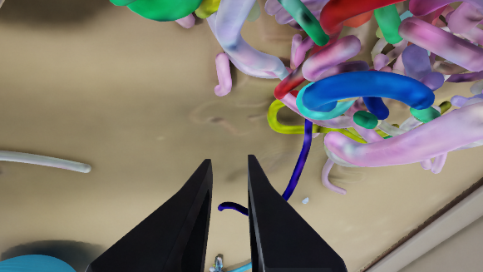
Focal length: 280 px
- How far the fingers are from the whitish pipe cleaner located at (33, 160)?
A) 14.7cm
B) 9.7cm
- A
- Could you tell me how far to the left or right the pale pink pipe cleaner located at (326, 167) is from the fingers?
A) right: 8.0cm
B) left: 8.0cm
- A
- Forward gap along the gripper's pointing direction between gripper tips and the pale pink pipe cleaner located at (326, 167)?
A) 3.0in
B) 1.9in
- A
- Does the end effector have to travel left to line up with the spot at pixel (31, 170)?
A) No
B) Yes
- B
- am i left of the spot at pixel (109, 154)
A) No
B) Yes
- A
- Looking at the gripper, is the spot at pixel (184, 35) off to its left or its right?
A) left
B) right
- A
